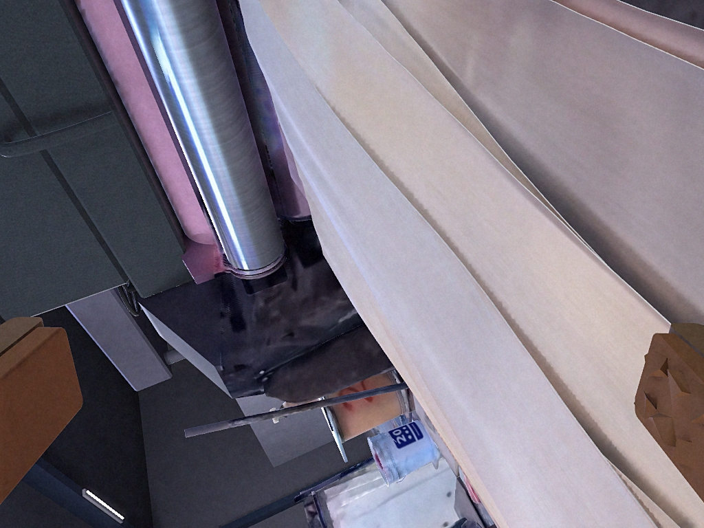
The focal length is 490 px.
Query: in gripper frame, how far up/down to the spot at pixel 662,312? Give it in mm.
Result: down: 93 millimetres
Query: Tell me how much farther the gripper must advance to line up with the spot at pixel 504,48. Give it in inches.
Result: ~11.5 inches
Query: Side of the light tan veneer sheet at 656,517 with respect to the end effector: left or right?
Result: right
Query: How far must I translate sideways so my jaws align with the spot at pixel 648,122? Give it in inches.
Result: right: 5.2 inches
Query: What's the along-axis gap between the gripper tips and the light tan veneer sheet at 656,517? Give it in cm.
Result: ~18.5 centimetres
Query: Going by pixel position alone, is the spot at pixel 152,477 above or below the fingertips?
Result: below
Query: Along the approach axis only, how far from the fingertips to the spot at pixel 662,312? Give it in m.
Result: ~0.200 metres
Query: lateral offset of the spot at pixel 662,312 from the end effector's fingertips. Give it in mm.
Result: right: 171 millimetres
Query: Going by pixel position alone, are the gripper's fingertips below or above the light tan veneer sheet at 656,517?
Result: above
